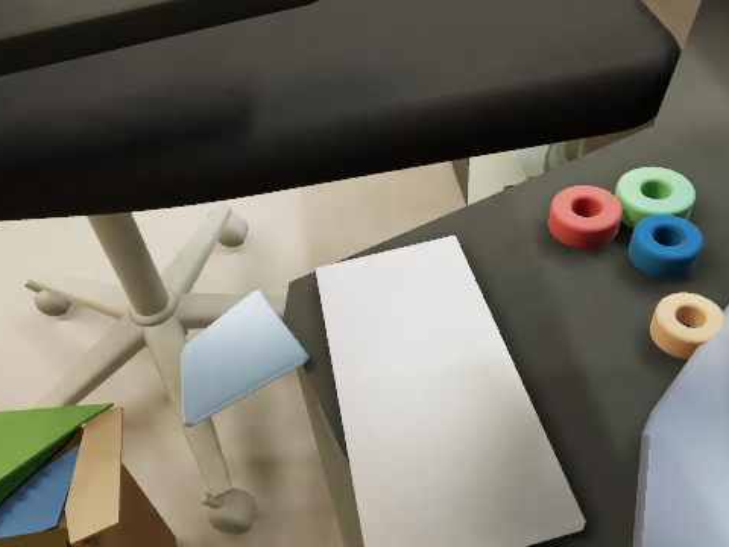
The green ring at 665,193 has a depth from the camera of 0.379 metres.
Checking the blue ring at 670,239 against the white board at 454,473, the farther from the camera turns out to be the blue ring.
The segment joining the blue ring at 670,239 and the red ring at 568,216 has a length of 0.050 metres.
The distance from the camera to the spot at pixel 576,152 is 0.788 metres.
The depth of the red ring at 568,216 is 0.364 metres.
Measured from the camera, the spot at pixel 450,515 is 0.271 metres away.
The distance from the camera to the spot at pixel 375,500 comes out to 0.278 metres.
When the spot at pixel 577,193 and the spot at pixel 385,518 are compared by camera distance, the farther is the spot at pixel 577,193.
